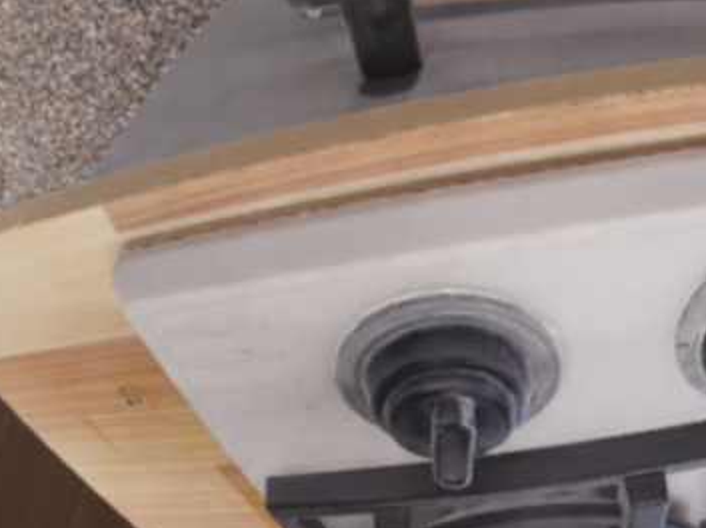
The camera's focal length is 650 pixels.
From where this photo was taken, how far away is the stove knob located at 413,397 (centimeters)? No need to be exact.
12 centimeters.
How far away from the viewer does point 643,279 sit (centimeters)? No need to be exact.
12 centimeters.
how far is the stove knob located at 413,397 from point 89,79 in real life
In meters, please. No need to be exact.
0.70 meters.
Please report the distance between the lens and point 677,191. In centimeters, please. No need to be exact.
11 centimeters.
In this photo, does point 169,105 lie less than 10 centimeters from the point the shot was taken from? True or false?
False.
